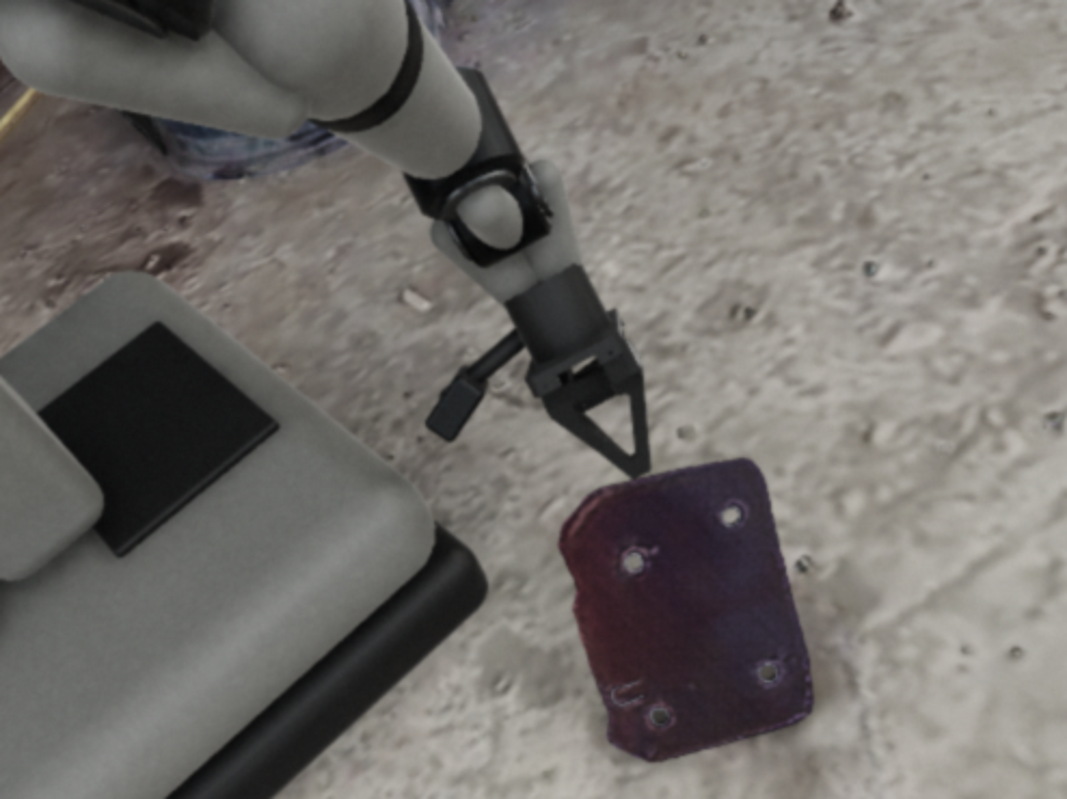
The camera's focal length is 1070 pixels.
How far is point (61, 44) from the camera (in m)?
0.313
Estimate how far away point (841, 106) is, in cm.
115.0
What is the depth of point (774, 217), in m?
1.081
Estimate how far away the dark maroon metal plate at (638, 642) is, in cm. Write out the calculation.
Real span ≈ 20.6 cm
Opposite edges: (651, 475), (718, 747)
Apparent span = sqrt((718 - 651)^2 + (747 - 475)^2) = 280 px
Depth = focal length * real span / apparent span = 1070 * 20.6 / 280 = 78.7 cm
